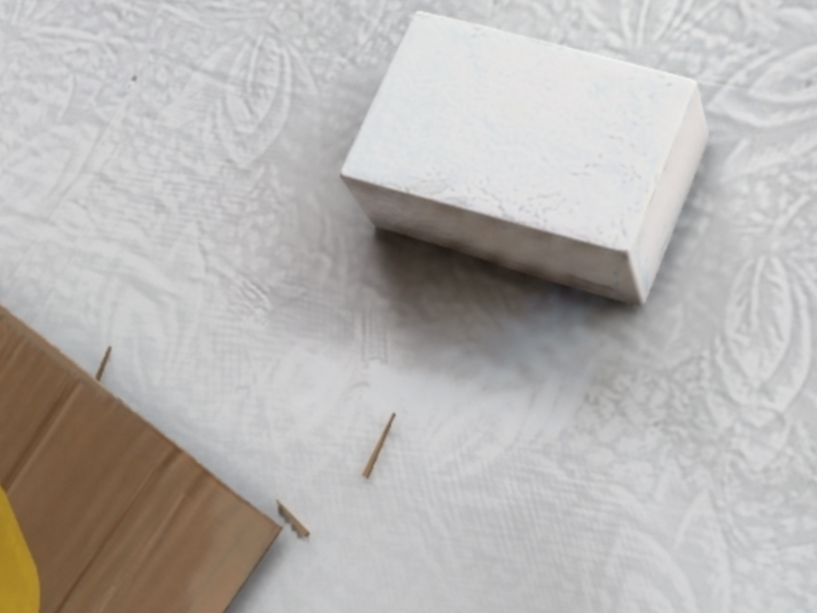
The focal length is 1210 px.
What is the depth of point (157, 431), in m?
0.387
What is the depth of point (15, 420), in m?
0.397
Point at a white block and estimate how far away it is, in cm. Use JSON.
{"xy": [548, 117], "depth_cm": 36.7}
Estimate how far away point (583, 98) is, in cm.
36.7
